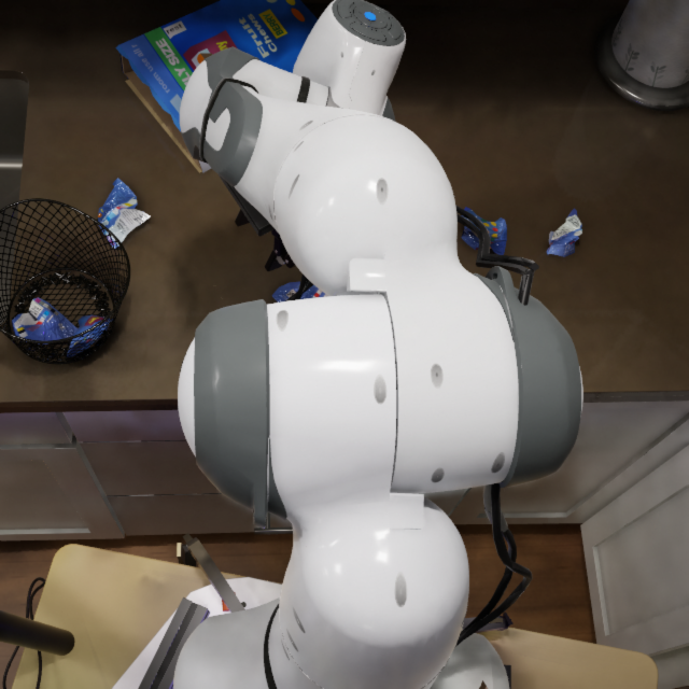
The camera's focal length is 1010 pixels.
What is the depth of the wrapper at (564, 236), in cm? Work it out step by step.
Actual span ≈ 6.4 cm
Edge pixels: (557, 255), (575, 208)
Span in pixels = √((575 - 557)² + (255 - 208)²) = 50 px
Distance = focal length × actual span / span in pixels = 1010 × 6.4 / 50 = 129.3 cm
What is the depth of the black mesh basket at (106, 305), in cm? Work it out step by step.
Actual span ≈ 19.1 cm
Edge pixels: (65, 203), (65, 363)
Span in pixels = 363 - 203 = 160 px
Distance = focal length × actual span / span in pixels = 1010 × 19.1 / 160 = 120.6 cm
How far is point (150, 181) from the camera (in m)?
1.325
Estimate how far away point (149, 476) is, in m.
1.567
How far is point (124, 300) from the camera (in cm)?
125.5
